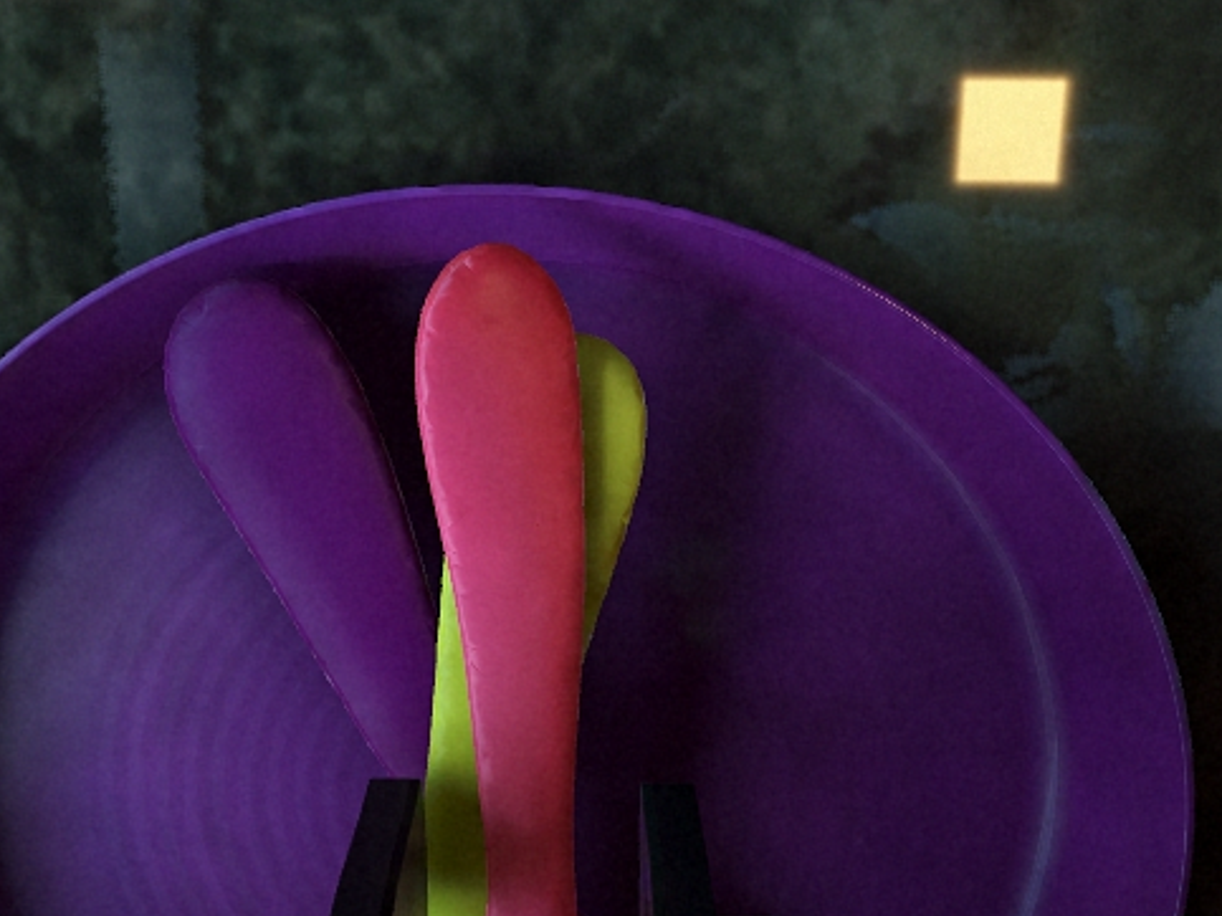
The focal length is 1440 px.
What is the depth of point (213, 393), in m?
0.179
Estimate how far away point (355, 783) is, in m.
0.211
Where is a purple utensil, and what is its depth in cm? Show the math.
Location: (294, 484)
Edges: (263, 572), (399, 491)
Size in pixels = √((399 - 263)² + (572 - 491)²) = 158 px
Actual size ≈ 2.1 cm
Depth = focal length × actual size / size in pixels = 1440 × 2.1 / 158 = 19.1 cm
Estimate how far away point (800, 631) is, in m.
0.205
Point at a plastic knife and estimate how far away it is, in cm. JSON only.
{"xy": [535, 565], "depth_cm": 17.2}
